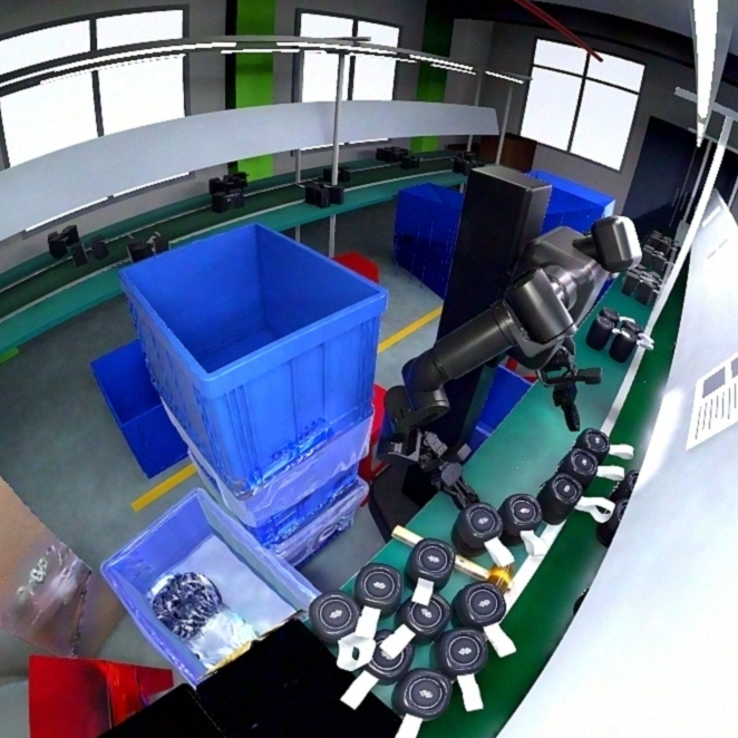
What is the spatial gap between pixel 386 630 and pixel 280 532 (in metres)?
0.684

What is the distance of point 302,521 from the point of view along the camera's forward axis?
1387mm

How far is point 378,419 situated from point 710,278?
1.606 metres

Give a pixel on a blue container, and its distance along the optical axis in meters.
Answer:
(181, 539), 1.432 meters

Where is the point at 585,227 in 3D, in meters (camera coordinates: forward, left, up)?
(2.291, -1.379, 0.909)

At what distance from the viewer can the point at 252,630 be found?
1317mm

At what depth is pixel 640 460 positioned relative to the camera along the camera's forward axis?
50.57 inches

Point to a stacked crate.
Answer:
(229,351)

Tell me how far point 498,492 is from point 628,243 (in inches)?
31.59

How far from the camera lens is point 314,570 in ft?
5.459

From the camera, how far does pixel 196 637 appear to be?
4.102 ft

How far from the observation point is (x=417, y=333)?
3.052 metres

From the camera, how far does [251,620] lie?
1346mm

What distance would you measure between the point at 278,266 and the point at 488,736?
4.707 ft

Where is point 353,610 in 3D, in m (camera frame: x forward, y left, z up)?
(0.760, 0.033, -0.501)

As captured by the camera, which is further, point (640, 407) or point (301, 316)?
point (640, 407)

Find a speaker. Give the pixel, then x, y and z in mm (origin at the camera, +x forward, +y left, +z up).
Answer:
(584,440), at (1162, -675, -223)

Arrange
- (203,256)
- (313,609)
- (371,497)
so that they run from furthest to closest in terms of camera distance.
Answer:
(371,497)
(203,256)
(313,609)

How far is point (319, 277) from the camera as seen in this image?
3.757 feet

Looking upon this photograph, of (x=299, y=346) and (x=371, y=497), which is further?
(x=371, y=497)
